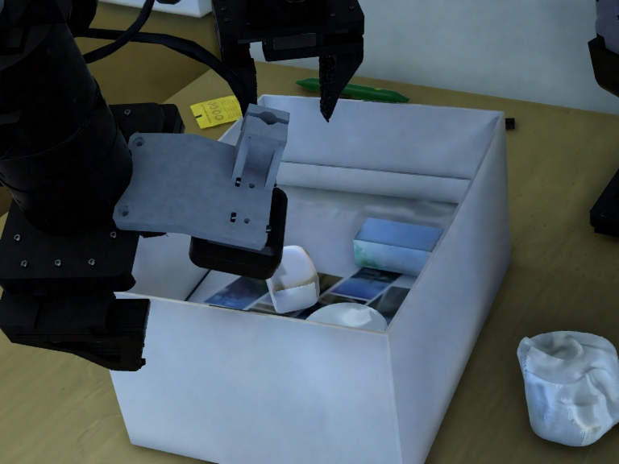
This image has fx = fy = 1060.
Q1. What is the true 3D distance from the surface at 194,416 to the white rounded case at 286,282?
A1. The distance is about 12.7 centimeters.

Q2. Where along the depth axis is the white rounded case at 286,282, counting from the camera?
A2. That's 80.7 centimeters.

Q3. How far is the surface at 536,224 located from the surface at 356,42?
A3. I get 31.0 centimeters.

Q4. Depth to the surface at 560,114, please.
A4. Its depth is about 113.3 centimeters.

